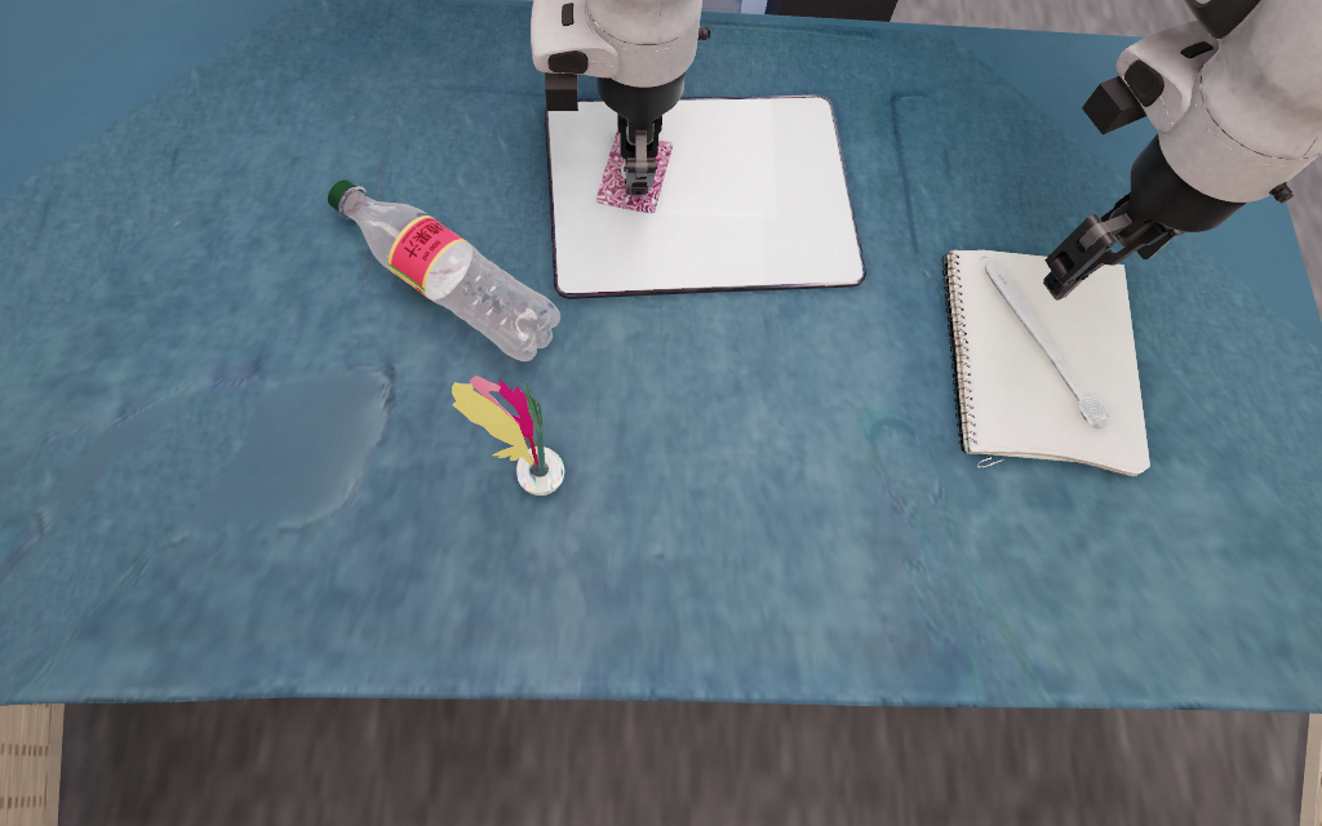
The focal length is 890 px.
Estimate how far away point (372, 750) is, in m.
1.366
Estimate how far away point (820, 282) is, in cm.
85.7
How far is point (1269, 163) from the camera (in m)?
0.539
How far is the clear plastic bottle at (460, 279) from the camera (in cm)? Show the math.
Physical span ≈ 23.4 cm
Opposite edges: (342, 196), (549, 342)
Span in the image = √((549 − 342)² + (342 − 196)²) = 253 px
Depth = focal length × physical span / span in the image = 890 × 23.4 / 253 = 82.3 cm
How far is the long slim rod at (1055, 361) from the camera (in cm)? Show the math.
Physical span ≈ 18.5 cm
Opposite edges: (985, 266), (1104, 426)
Span in the image = √((1104 − 985)² + (426 − 266)²) = 199 px
Depth = focal length × physical span / span in the image = 890 × 18.5 / 199 = 82.7 cm
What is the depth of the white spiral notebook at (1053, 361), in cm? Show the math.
Physical span ≈ 17.6 cm
Opposite edges: (954, 371), (1136, 354)
Span in the image = √((1136 − 954)² + (371 − 354)²) = 183 px
Depth = focal length × physical span / span in the image = 890 × 17.6 / 183 = 85.6 cm
